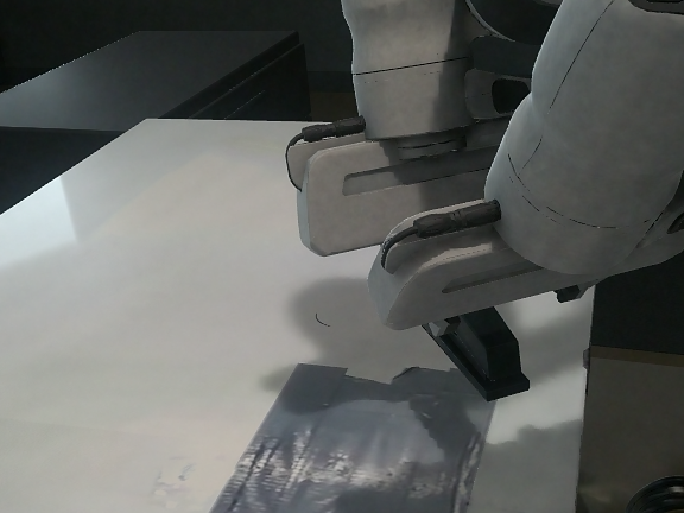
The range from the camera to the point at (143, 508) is 0.632 meters.
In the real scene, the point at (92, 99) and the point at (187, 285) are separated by 1.065 meters, point to point.
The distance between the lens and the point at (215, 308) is 0.887 meters.
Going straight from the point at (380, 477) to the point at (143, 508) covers 0.177 meters.
